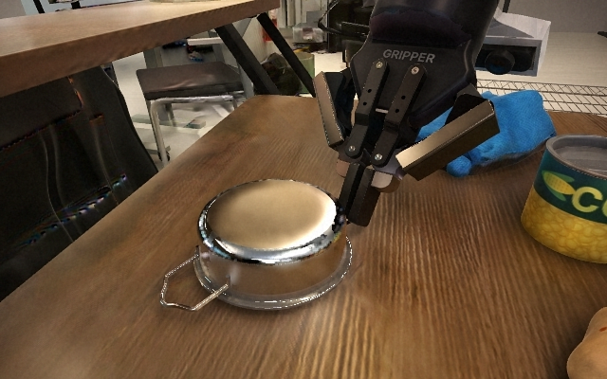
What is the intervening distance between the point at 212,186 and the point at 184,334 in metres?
0.146

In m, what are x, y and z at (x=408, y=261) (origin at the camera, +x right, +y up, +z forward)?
(0.065, -0.044, 0.223)

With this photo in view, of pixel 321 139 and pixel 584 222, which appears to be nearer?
pixel 584 222

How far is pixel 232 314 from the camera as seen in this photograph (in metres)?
0.190

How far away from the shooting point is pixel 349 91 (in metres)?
0.264

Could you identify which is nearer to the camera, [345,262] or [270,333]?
[270,333]

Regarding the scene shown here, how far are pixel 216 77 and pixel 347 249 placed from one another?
4.862ft

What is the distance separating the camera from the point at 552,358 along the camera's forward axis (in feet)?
0.545

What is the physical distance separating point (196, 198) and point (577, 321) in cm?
25.4

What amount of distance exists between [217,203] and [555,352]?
190 mm

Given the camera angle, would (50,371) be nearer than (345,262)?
Yes

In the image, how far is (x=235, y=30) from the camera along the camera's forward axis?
51.5cm

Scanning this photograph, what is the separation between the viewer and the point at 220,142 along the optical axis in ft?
1.247

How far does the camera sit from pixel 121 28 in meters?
0.198

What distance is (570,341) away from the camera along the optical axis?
173 mm

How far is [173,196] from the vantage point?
29.1 centimetres

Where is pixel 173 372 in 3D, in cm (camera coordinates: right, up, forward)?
(-5.9, -8.3, 16.3)
